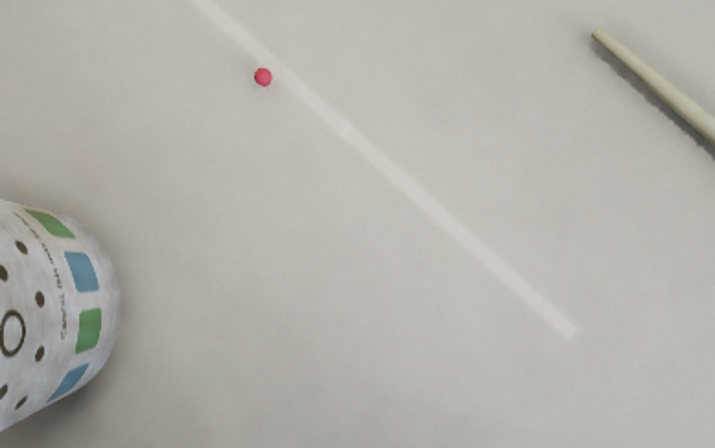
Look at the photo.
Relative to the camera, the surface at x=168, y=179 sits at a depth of 0.268 metres.
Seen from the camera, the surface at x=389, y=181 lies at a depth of 0.251 metres.
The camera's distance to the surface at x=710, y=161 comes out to 0.230 metres.
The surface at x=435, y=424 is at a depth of 0.247 metres.
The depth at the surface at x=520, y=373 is 0.241 metres.
